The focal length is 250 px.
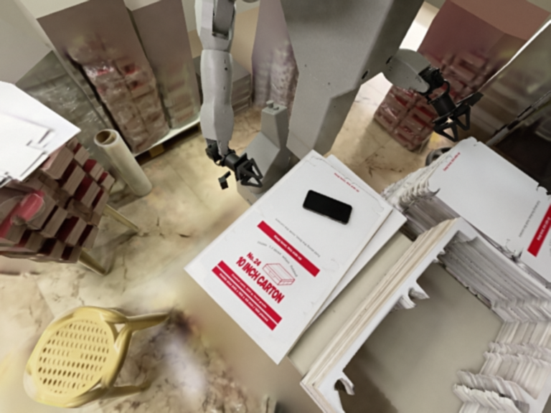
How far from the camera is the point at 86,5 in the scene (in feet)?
3.189

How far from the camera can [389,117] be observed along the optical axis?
2031mm

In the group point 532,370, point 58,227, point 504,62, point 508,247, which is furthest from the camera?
point 504,62

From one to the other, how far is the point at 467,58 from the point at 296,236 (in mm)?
1548

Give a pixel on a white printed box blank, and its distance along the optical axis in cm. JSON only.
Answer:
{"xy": [278, 254], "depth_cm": 79.5}

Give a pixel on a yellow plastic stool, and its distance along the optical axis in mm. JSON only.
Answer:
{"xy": [85, 343], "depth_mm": 908}

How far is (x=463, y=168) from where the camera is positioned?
0.889m

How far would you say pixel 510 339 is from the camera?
0.743 meters

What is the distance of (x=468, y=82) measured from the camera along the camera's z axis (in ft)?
4.941

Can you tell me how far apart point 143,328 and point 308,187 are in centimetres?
93.6

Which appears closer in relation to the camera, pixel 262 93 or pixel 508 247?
pixel 508 247

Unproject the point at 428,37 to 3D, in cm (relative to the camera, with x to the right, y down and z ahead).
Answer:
(94.7, -104.4, 153.5)

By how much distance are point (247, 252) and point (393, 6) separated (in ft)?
2.378

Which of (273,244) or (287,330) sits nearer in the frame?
(287,330)

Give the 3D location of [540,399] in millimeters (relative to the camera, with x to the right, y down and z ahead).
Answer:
(606, 440, 568)

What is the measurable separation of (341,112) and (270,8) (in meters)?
0.992

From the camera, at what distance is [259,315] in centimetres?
71.2

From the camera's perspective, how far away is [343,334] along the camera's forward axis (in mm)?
697

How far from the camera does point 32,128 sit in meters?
0.803
